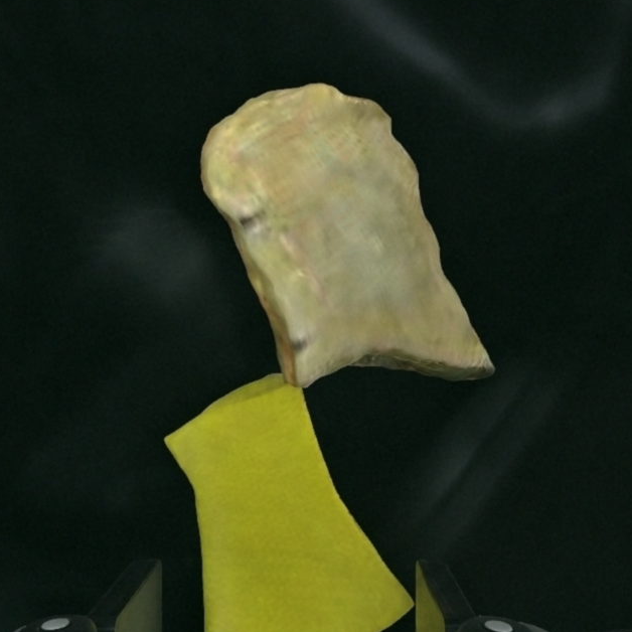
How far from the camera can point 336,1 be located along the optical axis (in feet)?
0.528

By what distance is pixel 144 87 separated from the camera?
0.161 metres

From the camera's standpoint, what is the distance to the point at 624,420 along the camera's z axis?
0.167 metres

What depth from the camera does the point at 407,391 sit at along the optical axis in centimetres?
19.1

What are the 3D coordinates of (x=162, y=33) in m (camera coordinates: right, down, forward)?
(-0.034, -0.063, 0.159)

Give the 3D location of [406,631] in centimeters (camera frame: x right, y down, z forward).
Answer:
(2.1, 7.5, 17.1)

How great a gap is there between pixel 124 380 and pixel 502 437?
0.314ft

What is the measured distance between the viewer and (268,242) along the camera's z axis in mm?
147

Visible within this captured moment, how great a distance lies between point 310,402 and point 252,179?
0.212ft

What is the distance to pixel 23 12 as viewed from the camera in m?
0.155

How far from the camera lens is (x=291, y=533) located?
5.94 inches

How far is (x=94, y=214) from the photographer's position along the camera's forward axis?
162mm

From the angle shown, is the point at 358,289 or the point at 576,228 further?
the point at 576,228

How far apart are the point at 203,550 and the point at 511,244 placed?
107 mm

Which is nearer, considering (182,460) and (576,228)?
(182,460)

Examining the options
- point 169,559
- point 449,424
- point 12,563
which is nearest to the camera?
point 12,563

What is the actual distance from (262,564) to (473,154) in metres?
0.108

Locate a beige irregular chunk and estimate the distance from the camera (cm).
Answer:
(315, 166), 15.4 cm
